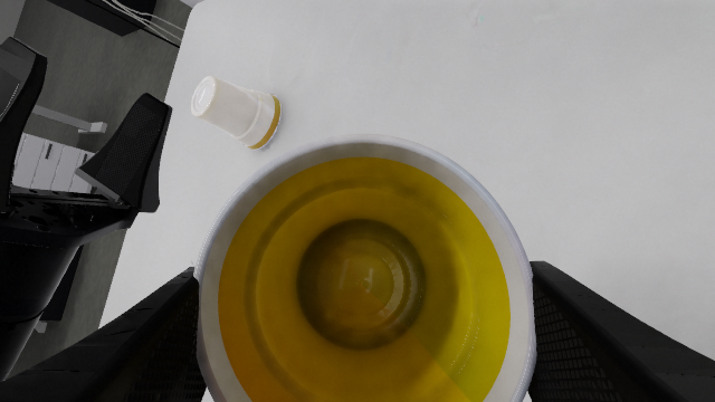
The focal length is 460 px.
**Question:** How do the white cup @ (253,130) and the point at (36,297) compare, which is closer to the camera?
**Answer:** The point at (36,297) is nearer the lens.

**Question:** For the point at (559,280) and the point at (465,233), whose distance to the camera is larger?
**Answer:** The point at (465,233) sits farther back.

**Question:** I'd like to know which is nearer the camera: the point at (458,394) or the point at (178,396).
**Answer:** The point at (178,396) is closer to the camera.

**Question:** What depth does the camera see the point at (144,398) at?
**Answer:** About 7.3 cm from the camera.

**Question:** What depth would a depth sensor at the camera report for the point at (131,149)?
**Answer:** Roughly 30.1 cm from the viewpoint.

